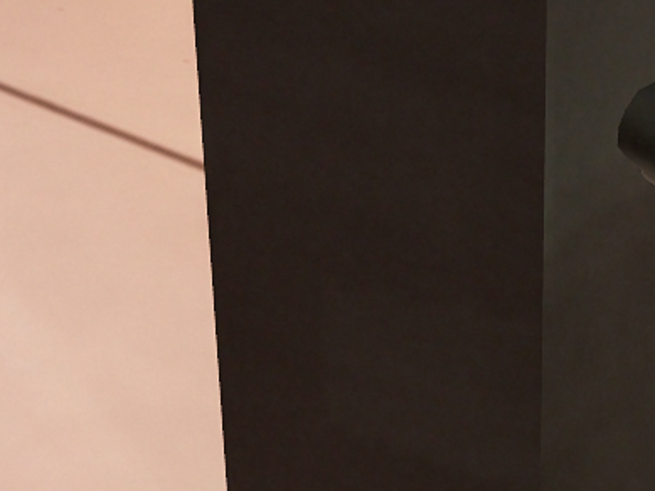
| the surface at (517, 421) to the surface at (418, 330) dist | 4.7 centimeters |
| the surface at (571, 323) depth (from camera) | 110.7 centimeters |
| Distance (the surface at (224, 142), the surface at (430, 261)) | 8.7 centimeters |
